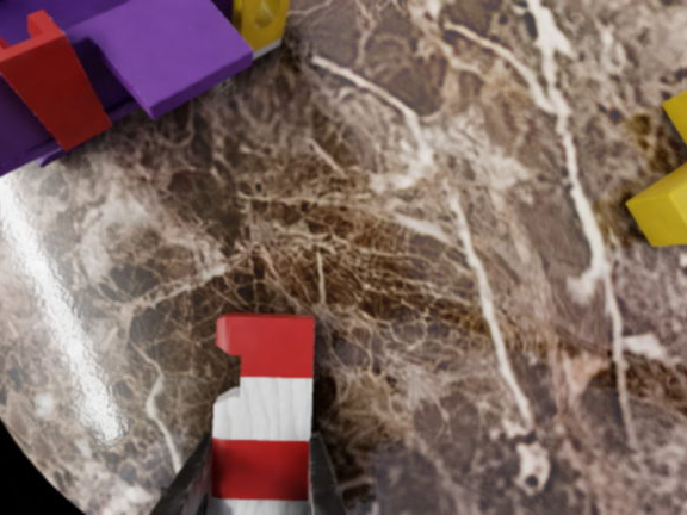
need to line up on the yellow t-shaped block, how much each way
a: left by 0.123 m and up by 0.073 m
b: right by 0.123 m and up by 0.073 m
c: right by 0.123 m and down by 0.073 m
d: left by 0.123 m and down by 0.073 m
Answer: b: right by 0.123 m and up by 0.073 m
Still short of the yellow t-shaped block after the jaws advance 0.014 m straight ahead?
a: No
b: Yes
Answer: b: Yes
